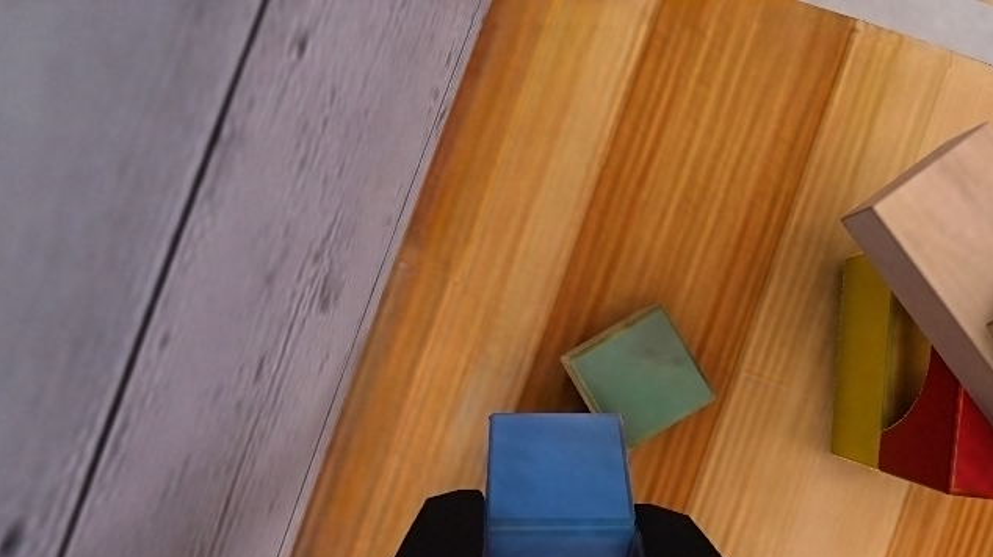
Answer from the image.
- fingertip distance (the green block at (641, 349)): 0.057 metres
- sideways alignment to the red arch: 0.088 metres right
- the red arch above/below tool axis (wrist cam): 0.011 metres up
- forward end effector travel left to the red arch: 0.009 metres
